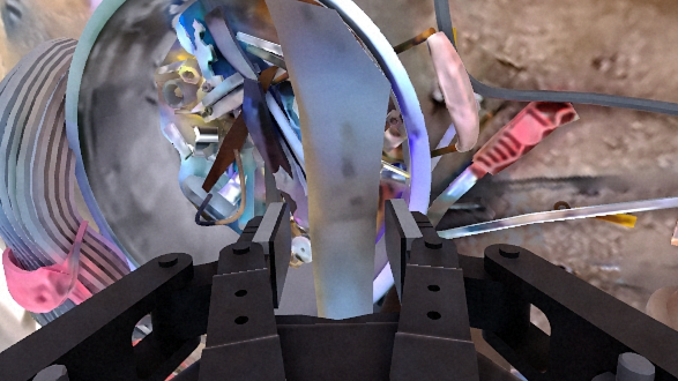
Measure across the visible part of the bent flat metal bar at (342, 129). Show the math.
Actual size: about 11.4 cm
Endpoints: (321, 5), (373, 307)
Size in pixels = sqrt((373 - 321)^2 + (307 - 5)^2) = 306 px
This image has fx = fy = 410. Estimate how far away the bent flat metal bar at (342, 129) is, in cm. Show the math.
Depth = focal length * actual size / size in pixels = 410 * 11.4 / 306 = 15.3 cm
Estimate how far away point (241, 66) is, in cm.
34.4
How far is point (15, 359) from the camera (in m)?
0.073
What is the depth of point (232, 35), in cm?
33.2
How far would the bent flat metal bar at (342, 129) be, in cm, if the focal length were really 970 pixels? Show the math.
Depth = focal length * actual size / size in pixels = 970 * 11.4 / 306 = 36.1 cm
